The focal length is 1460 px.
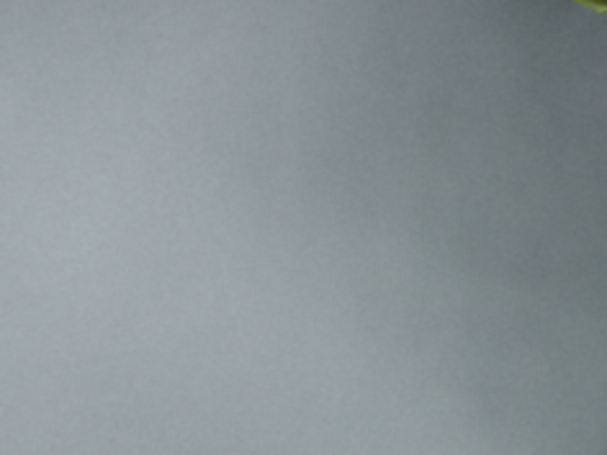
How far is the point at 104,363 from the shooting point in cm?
25.2

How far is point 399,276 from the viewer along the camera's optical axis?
249 millimetres

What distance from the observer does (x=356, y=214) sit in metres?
0.246

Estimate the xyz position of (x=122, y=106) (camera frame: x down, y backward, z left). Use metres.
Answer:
(-0.020, -0.240, 0.030)

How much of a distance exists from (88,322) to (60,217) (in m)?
0.019

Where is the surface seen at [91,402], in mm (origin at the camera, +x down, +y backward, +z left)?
(31, -254, 37)

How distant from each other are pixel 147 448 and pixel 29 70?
70 mm

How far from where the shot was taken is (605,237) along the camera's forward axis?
0.248 meters

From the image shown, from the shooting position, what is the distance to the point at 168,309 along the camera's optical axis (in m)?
0.250

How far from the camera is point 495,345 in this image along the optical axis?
0.830ft

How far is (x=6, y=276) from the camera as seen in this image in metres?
0.247

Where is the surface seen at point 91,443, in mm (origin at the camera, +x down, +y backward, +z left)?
(38, -256, 37)

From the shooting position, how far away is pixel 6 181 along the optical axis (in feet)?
0.796

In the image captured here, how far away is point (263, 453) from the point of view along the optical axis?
10.14 inches
